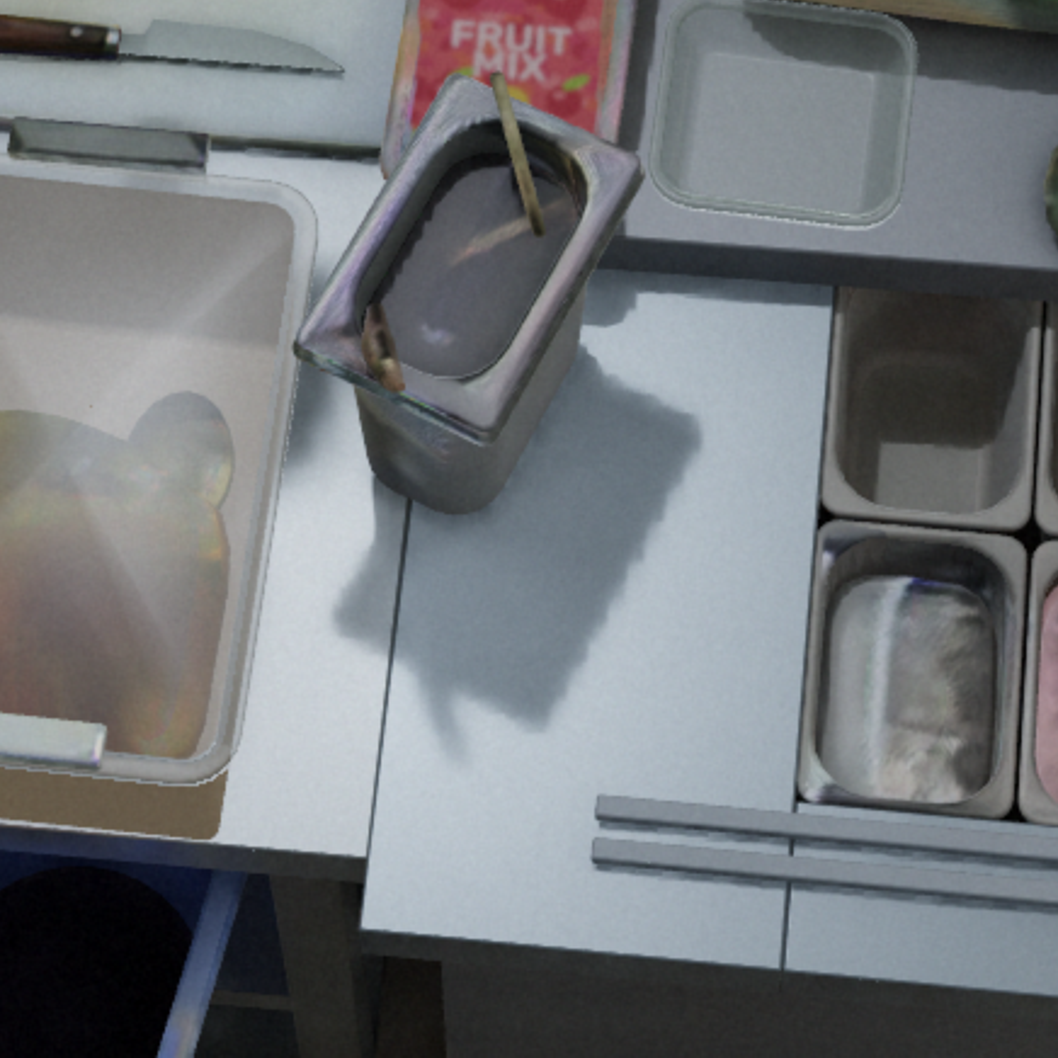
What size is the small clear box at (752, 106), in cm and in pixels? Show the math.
Physical size ≈ 13.0 cm
Edge pixels: (657, 95), (909, 126)
Size in pixels = √((909 - 657)² + (126 - 95)²) = 254 px
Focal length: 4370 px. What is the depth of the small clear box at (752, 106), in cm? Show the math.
Depth = focal length × physical size / size in pixels = 4370 × 13.0 / 254 = 223.7 cm
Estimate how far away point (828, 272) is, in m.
2.26
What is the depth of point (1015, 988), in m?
2.12
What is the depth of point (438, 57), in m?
2.23
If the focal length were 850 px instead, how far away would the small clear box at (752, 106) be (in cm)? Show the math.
Depth = focal length × physical size / size in pixels = 850 × 13.0 / 254 = 43.5 cm
